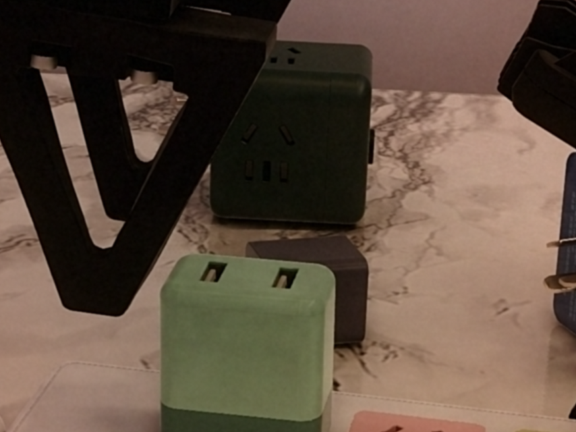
<question>From pixel (338, 116), how far is the light green usb plug located at (231, 314)?
[A] 25.0 centimeters
[B] 9.8 centimeters
[C] 15.6 centimeters
[D] 39.9 centimeters</question>
<answer>[A] 25.0 centimeters</answer>
<question>how far apart pixel (405, 300) and pixel (409, 260)
[A] 3.7 centimeters
[B] 2.3 centimeters
[C] 9.6 centimeters
[D] 6.0 centimeters</question>
<answer>[A] 3.7 centimeters</answer>
<question>From the camera, how far is the light green usb plug located at (231, 314)?
[A] 24.2 centimeters
[B] 48.6 centimeters
[C] 97.6 centimeters</question>
<answer>[B] 48.6 centimeters</answer>
<question>Pixel (434, 258) — depth?
[A] 122.3 centimeters
[B] 207.2 centimeters
[C] 72.2 centimeters</question>
<answer>[C] 72.2 centimeters</answer>
<question>nearer the camera? pixel (321, 387) or pixel (405, 300)
[A] pixel (405, 300)
[B] pixel (321, 387)</question>
<answer>[B] pixel (321, 387)</answer>
<question>Give an estimate of the distance between pixel (366, 316) and pixel (434, 258).
[A] 2.4 centimeters
[B] 3.8 centimeters
[C] 6.1 centimeters</question>
<answer>[C] 6.1 centimeters</answer>
<question>So how far away from us is pixel (65, 329) in this picture?
[A] 65.0 centimeters
[B] 124.7 centimeters</question>
<answer>[A] 65.0 centimeters</answer>
<question>Compute the depth of pixel (338, 116) in camera coordinates.
[A] 49.5 centimeters
[B] 72.6 centimeters</question>
<answer>[B] 72.6 centimeters</answer>
